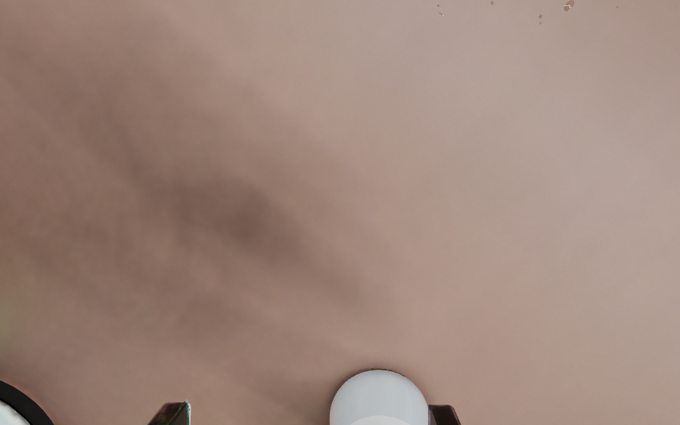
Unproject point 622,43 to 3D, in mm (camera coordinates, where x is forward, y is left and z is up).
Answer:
(286, -168, 100)

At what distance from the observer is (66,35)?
30.5 centimetres

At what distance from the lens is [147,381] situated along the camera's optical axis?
0.357 meters

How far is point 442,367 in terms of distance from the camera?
341 millimetres

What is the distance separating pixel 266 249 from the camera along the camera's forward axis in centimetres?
32.9

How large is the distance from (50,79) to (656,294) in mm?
417

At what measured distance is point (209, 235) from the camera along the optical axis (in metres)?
0.329

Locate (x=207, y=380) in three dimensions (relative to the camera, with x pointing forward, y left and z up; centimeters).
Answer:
(35.4, 9.5, -12.1)

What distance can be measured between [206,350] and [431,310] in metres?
0.161

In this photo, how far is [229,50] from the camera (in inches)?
11.85

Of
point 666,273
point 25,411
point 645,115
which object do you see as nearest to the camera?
point 645,115

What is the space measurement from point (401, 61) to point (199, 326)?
225 mm

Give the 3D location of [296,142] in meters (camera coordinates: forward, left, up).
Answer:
(0.311, 0.028, 0.045)

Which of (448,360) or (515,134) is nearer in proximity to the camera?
(515,134)

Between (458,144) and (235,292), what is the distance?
179 mm

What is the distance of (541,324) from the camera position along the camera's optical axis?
32.9 centimetres

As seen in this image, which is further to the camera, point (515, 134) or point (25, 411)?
point (25, 411)

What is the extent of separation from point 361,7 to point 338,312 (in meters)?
0.197

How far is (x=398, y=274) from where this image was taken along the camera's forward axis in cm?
32.7

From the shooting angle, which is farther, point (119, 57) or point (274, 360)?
point (274, 360)

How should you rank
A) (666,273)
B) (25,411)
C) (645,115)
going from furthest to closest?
(25,411), (666,273), (645,115)

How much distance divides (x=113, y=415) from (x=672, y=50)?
44.8 centimetres

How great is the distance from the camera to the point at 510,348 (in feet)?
1.097
